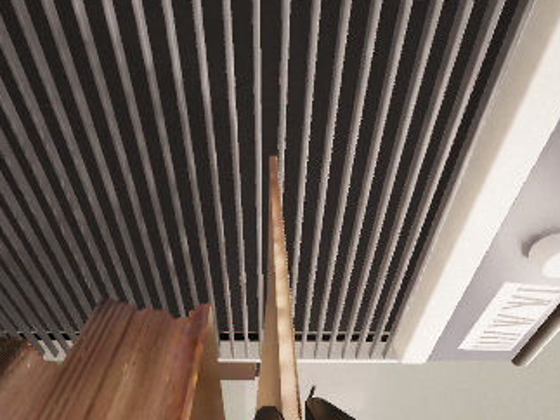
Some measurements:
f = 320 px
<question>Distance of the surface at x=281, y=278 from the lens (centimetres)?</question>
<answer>Approx. 10.2 centimetres.</answer>
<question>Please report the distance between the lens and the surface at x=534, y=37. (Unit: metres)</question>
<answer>Approx. 0.173 metres.</answer>
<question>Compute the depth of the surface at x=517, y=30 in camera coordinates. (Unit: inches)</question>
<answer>Approx. 6.4 inches.</answer>
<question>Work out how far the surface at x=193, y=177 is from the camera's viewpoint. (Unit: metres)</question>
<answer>Approx. 0.207 metres.</answer>
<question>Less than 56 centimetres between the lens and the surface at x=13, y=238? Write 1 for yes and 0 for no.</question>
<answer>1</answer>
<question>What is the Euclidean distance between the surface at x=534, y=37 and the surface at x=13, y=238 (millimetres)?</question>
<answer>Approx. 359 millimetres.</answer>
